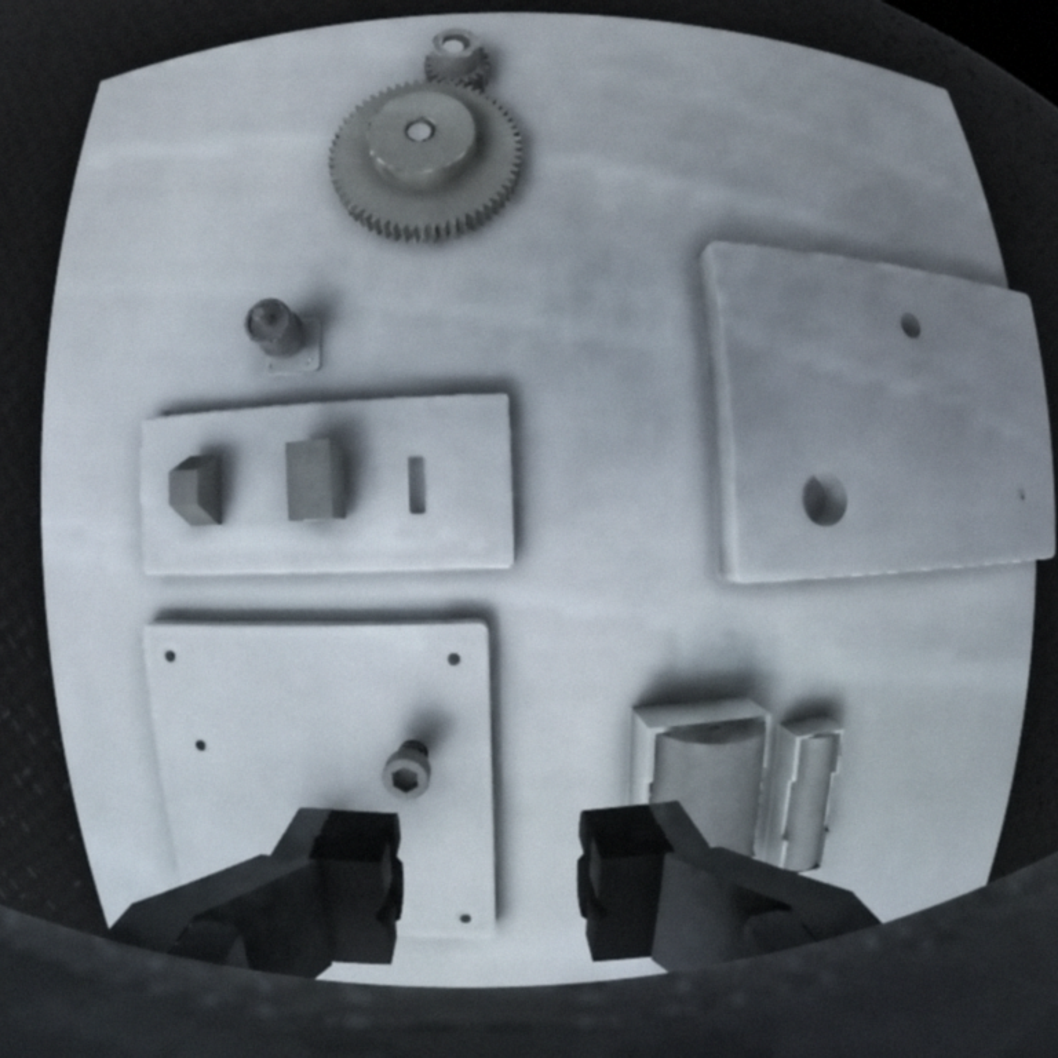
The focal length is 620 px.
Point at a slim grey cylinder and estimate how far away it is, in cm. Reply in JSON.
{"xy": [798, 854], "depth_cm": 16.7}
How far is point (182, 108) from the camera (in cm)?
18.3
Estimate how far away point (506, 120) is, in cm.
17.1
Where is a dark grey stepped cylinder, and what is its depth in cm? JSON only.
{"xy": [272, 314], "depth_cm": 15.8}
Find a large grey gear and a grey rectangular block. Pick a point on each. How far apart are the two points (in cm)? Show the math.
Large grey gear: at (456, 200), depth ≈ 17.1 cm
Grey rectangular block: at (317, 471), depth ≈ 15.8 cm
Offset in the image plane ≈ 9.3 cm
Depth offset = 17.1 − 15.8 = 1.3 cm
Distance = √(offset in the image plane² + depth offset²) = √(9.3² + 1.3²) = 9.4 cm
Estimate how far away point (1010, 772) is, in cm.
17.9
